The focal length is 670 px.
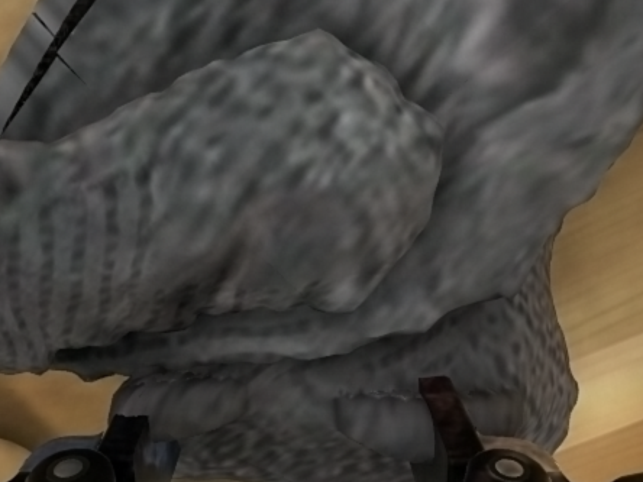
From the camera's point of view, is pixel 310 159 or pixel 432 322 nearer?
pixel 310 159

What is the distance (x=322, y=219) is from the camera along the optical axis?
0.324 ft

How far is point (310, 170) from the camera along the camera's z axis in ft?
0.310

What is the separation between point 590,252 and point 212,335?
0.106 metres

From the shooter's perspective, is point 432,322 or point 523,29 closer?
point 523,29

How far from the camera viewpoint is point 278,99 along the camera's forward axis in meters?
0.093

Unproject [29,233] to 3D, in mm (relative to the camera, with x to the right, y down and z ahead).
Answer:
(-47, -1, 107)

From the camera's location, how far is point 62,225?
0.106 m

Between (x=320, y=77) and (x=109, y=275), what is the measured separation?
4.8 cm

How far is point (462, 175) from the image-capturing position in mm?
110

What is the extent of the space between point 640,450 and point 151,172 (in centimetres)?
16.7

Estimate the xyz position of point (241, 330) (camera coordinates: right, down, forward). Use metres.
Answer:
(-0.015, 0.017, 0.126)

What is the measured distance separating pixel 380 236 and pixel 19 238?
58mm

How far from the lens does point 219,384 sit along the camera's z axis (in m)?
0.126

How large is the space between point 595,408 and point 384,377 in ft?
0.302

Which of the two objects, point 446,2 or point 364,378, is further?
point 364,378

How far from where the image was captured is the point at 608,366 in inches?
7.37

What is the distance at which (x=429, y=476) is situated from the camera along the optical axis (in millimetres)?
119

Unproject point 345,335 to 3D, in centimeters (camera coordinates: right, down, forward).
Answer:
(0.4, 1.7, 12.2)

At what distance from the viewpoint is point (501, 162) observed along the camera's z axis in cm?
10.7

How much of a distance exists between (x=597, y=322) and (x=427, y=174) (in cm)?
10.8
